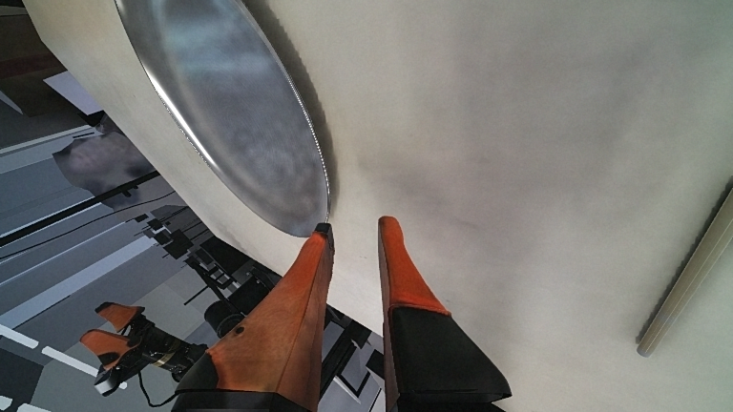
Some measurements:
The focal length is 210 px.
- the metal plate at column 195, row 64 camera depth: 19.2 cm
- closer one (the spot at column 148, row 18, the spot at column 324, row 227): the spot at column 324, row 227
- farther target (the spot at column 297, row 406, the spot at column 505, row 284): the spot at column 505, row 284
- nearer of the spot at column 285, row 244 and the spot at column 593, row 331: the spot at column 593, row 331
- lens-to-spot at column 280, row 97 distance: 15.3 cm
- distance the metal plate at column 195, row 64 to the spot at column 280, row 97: 11.2 cm
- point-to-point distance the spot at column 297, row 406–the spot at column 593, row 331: 15.9 cm
